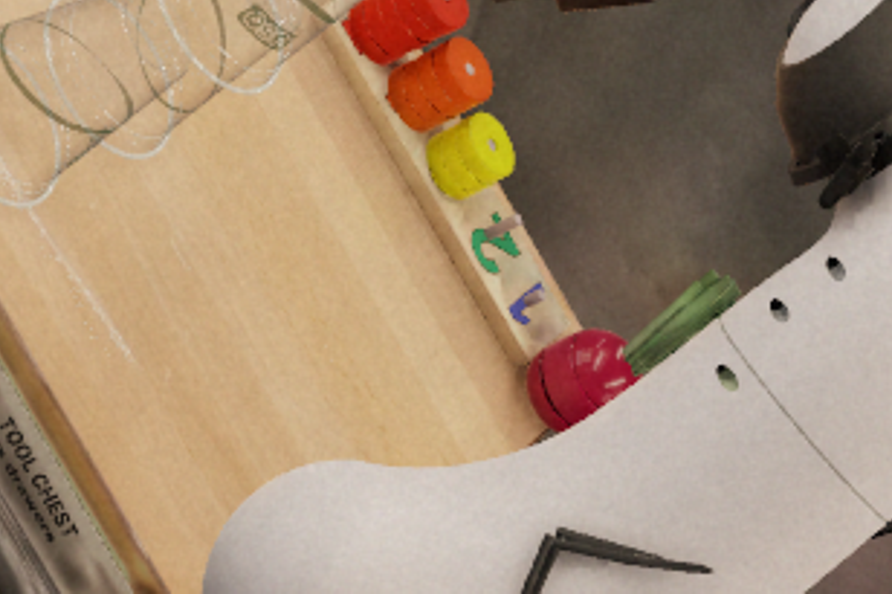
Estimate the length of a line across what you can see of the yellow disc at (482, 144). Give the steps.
Real span ≈ 3.7 cm
Edges: (468, 116), (500, 179)
Apparent span = sqrt((500 - 468)^2 + (179 - 116)^2) = 71 px
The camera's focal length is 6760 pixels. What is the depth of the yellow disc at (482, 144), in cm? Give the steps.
Distance = focal length * real span / apparent span = 6760 * 3.7 / 71 = 352.3 cm
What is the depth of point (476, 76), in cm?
353.9
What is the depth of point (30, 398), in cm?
323.8
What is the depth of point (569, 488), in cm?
277.3
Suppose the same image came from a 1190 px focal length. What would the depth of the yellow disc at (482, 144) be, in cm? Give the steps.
Distance = focal length * real span / apparent span = 1190 * 3.7 / 71 = 62.0 cm
